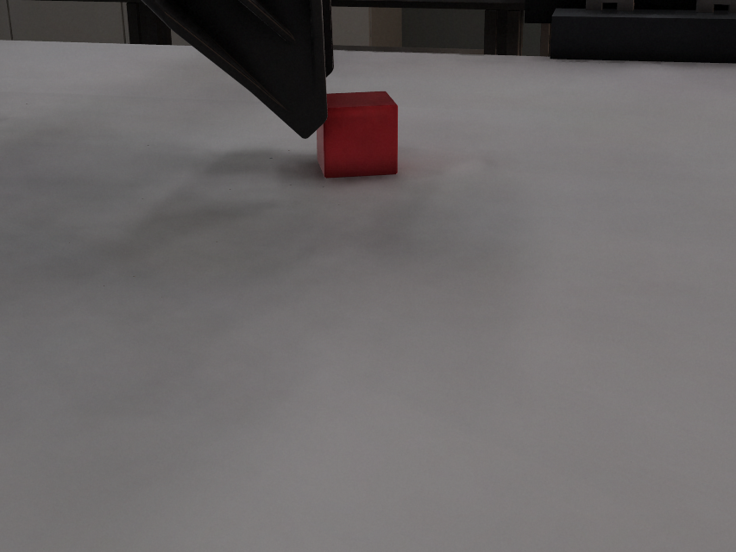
The camera is separated from point (658, 279) by 0.328 m.
In this photo, of point (539, 508) and the red block at (372, 130), the more distant one is the red block at (372, 130).
Between point (653, 276) and point (535, 393), the object deeper in the scene is point (653, 276).
The Euclidean distance from the red block at (372, 130) to point (535, 393) measures 0.196 m.
The depth of point (697, 162) is 0.451 m.
Depth-wise, of point (304, 433) and point (313, 78), the nearer is point (304, 433).
